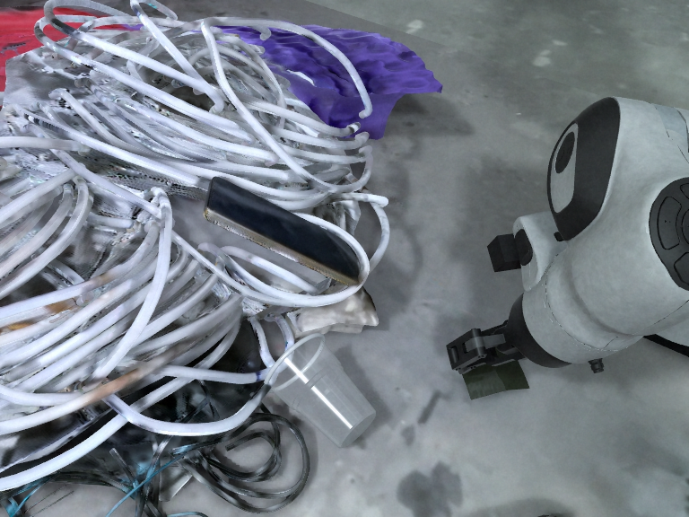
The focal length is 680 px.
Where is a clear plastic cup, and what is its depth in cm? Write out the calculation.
Pixel: (309, 393)
Endpoints: (284, 351), (364, 431)
Size in the image = √((364 − 284)² + (431 − 351)²) = 113 px
Actual size ≈ 11.1 cm
Depth = focal length × actual size / size in the image = 680 × 11.1 / 113 = 66.8 cm
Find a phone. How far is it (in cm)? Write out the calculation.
Pixel: (327, 251)
Endpoints: (206, 195), (359, 271)
Size in the image = √((359 − 206)² + (271 − 195)²) = 171 px
Actual size ≈ 17.1 cm
Depth = focal length × actual size / size in the image = 680 × 17.1 / 171 = 68.0 cm
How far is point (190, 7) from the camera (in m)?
1.337
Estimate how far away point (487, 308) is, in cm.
81.9
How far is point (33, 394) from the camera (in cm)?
55.0
